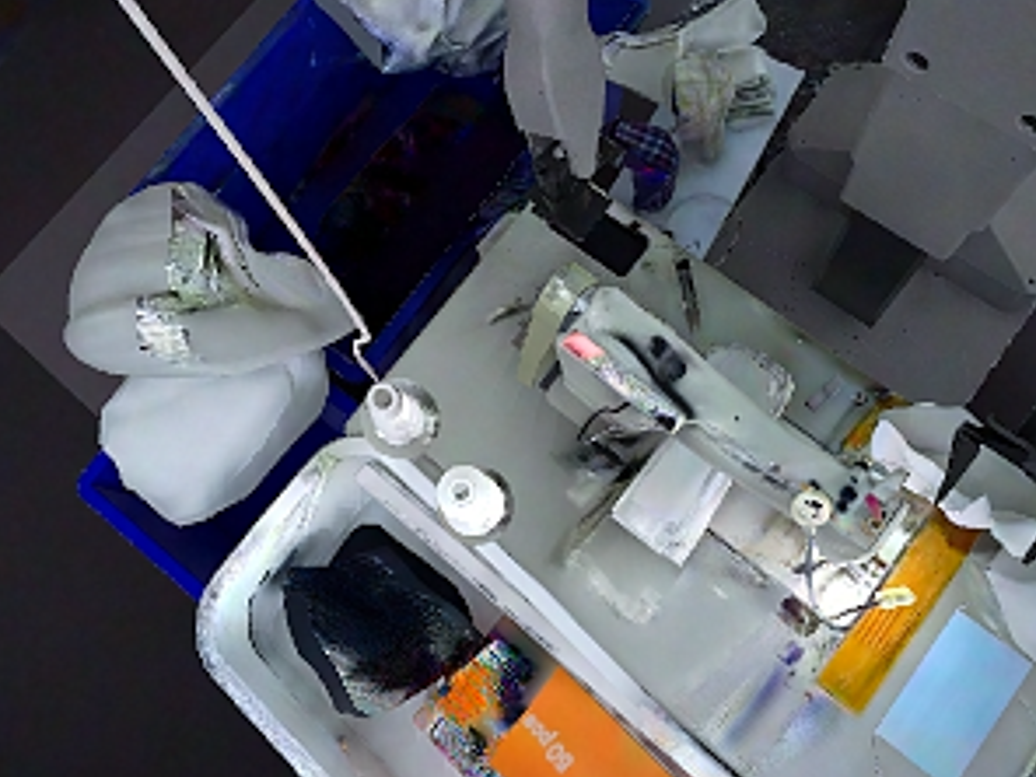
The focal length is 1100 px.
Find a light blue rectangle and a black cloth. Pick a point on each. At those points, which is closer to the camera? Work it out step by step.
Light blue rectangle: pixel (939, 733), depth ~ 125.4 cm
Black cloth: pixel (397, 596), depth ~ 145.8 cm
Compare the depths: 125.4 < 145.8
Answer: light blue rectangle
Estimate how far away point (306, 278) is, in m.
1.792
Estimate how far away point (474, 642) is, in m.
1.416
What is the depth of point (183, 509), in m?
1.638
